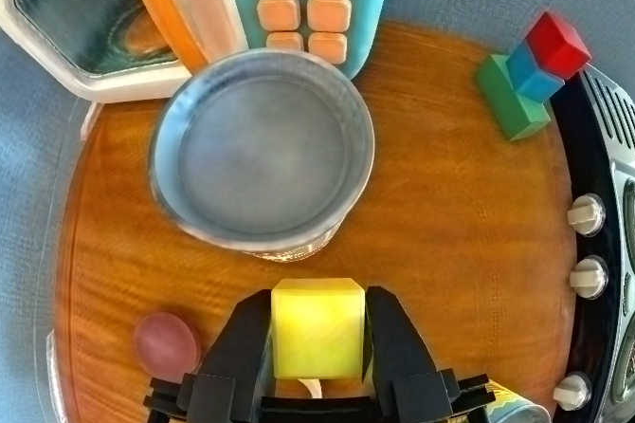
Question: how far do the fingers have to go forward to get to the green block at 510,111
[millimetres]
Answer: 97 millimetres

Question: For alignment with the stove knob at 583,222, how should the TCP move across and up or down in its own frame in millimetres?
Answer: 204 millimetres to the right, 3 millimetres up

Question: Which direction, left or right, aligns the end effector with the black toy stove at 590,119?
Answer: Right

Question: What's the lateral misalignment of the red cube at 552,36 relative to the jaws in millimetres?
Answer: 138 millimetres to the right

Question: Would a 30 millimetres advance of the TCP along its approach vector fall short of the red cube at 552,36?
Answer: Yes

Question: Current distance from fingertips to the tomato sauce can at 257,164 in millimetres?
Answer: 54 millimetres

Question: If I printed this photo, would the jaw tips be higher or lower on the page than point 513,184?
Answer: Lower

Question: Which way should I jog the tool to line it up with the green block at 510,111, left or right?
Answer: Right

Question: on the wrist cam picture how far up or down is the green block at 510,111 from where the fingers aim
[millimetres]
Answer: 63 millimetres up

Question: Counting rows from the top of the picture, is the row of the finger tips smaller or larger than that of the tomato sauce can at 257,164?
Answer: Larger

